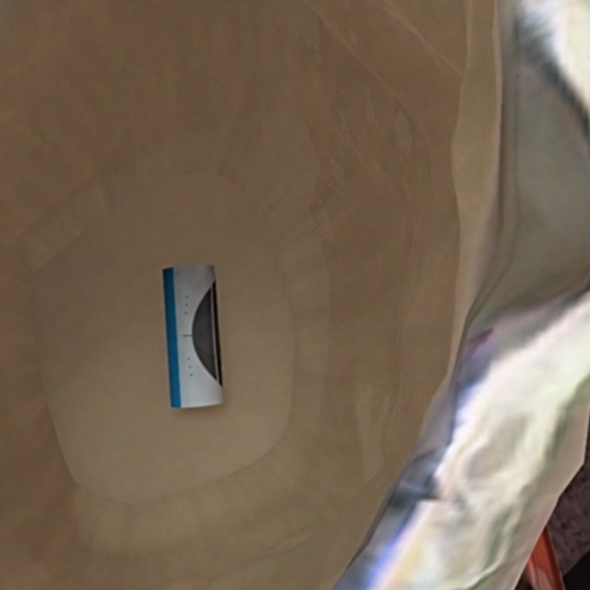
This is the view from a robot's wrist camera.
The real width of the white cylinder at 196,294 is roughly 4.8 centimetres.
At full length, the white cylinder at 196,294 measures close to 12.3 centimetres.
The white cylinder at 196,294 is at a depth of 75.2 centimetres.
